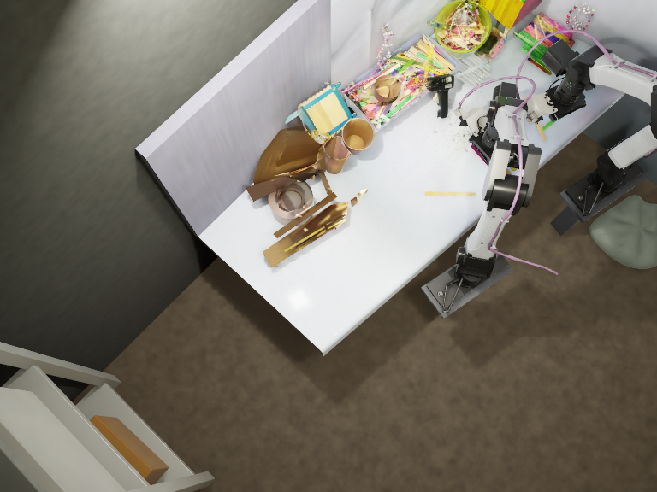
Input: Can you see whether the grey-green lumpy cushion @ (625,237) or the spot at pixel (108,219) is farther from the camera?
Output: grey-green lumpy cushion @ (625,237)
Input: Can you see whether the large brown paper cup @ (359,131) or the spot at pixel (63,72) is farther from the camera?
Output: large brown paper cup @ (359,131)
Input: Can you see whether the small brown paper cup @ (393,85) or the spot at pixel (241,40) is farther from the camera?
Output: small brown paper cup @ (393,85)
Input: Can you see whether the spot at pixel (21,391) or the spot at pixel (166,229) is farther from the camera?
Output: spot at pixel (166,229)
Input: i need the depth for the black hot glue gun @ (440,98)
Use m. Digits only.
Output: 1.76
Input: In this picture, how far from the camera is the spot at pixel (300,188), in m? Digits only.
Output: 1.71
